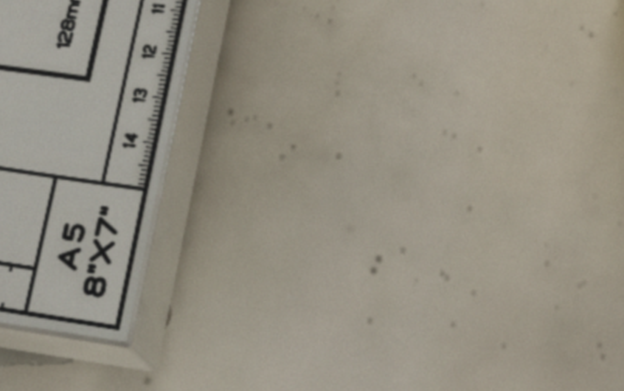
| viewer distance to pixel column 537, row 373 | 30.8 cm. |
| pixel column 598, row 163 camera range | 32.0 cm. |
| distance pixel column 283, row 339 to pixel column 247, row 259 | 2.0 cm. |
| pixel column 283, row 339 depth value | 31.4 cm. |
